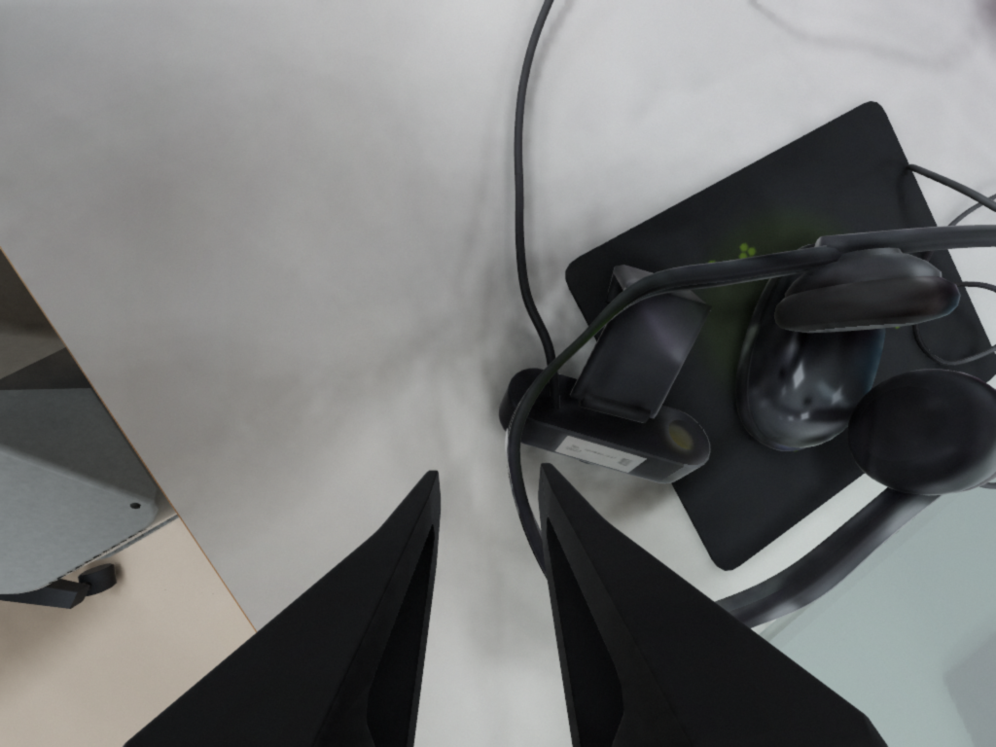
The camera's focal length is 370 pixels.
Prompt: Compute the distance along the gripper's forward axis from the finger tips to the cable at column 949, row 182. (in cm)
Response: 11.5cm

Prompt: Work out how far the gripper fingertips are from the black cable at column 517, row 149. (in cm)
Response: 14.4cm

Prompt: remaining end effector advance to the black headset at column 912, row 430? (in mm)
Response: 28mm

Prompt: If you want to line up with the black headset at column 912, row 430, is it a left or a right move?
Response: right

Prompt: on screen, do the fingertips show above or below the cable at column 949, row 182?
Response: below

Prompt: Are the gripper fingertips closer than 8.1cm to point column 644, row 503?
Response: nope

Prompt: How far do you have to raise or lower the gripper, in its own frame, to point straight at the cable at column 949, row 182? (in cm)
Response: up by 7.8cm

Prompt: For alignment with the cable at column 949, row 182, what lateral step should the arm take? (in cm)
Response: right by 22.9cm

